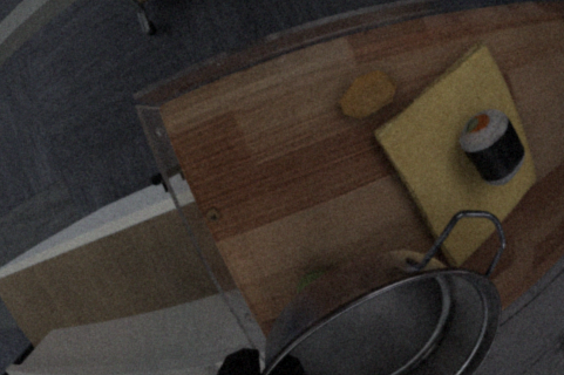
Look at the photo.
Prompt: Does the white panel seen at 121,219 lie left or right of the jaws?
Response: Aligning the TCP with the white panel seen at 121,219 requires a shift to the left.

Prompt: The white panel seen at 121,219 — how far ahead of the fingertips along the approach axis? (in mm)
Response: The forward distance from the fingertips along the gripper's pointing direction to the white panel seen at 121,219 is 178 millimetres.

